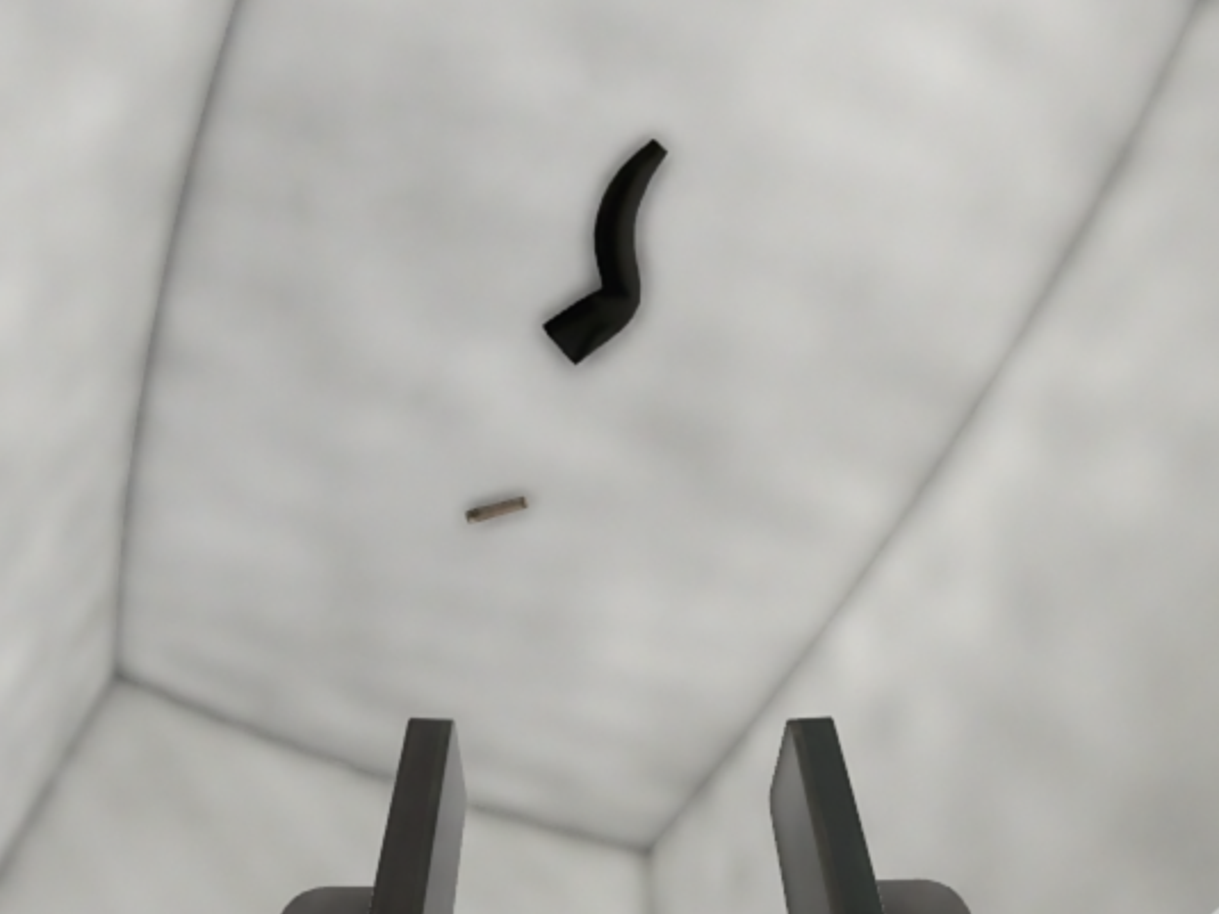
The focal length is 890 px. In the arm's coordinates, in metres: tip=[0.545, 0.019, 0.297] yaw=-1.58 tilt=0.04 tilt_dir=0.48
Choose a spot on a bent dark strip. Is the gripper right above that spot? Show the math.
Bent dark strip: at (614, 235)
Where the gripper would land: (612, 226)
Offset right in the image: about 0.001 m
Offset up in the image: about -0.004 m
Image right, in the arm's axes = (cos(yaw), sin(yaw)) = (cos(-1.58), sin(-1.58)) = (-0.009, -1.000)
Image up, in the arm's axes = (-sin(yaw), cos(yaw)) = (1.000, -0.009)
Move = offset right * image right + offset up * image up = 0.001 * (-0.009, -1.000) + (-0.004) * (1.000, -0.009) = (-0.004, -0.001) m
Goal = tip + move = (0.545, 0.019) + (-0.004, -0.001) = (0.541, 0.018) m
Length of the move = sqrt((-0.004)^2 + (-0.001)^2) = 0.004 m
Lined up (within 0.02 m)? 0.004 < 0.02, so yes
